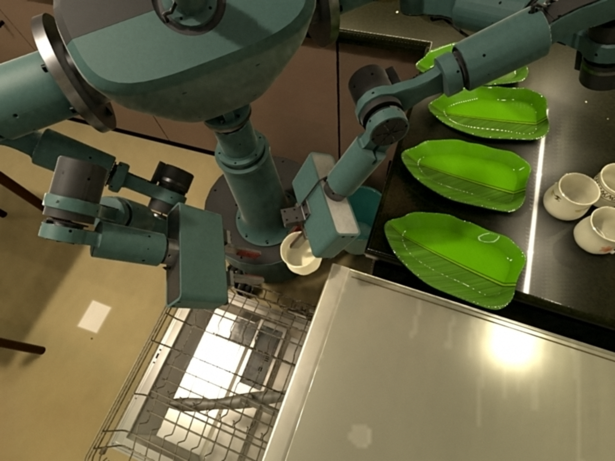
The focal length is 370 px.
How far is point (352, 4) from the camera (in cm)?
58.5
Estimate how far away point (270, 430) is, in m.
1.21
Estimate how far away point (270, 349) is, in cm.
129.2
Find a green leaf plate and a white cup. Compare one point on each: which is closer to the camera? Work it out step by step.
Green leaf plate: pixel (478, 113), depth ≈ 81.3 cm
White cup: pixel (571, 198), depth ≈ 70.3 cm
Comparison: 70.3 < 81.3
Closer: white cup
